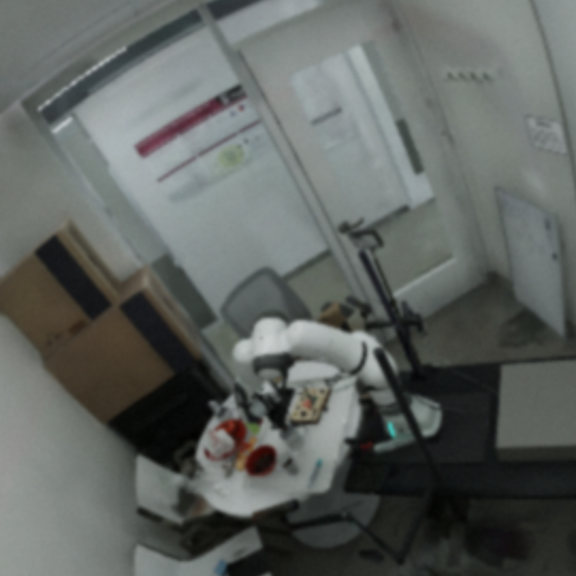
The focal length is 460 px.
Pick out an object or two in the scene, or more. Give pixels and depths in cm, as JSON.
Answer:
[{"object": "grey rectangular box", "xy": [532, 402], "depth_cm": 131.7}]

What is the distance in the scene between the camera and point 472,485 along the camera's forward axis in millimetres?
1281

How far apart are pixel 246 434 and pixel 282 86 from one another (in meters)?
1.92

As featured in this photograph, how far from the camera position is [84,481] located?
201.9cm

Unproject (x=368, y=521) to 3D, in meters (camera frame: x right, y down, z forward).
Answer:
(0.429, 1.253, 2.214)

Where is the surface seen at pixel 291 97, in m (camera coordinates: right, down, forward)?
(0.003, -1.117, 2.525)

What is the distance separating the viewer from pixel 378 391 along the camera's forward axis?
1451 mm

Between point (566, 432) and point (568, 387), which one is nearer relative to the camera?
point (566, 432)

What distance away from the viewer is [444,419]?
1538 mm

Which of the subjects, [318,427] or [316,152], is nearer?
[318,427]

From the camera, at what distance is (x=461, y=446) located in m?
1.41

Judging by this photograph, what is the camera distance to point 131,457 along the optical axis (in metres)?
2.63

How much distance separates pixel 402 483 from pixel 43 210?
233.5 centimetres

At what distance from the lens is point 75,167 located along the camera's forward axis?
2.37 metres

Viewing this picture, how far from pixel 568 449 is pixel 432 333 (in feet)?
6.83

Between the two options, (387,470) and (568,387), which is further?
(387,470)

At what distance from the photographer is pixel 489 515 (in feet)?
6.28

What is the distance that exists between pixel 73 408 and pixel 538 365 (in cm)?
236.4
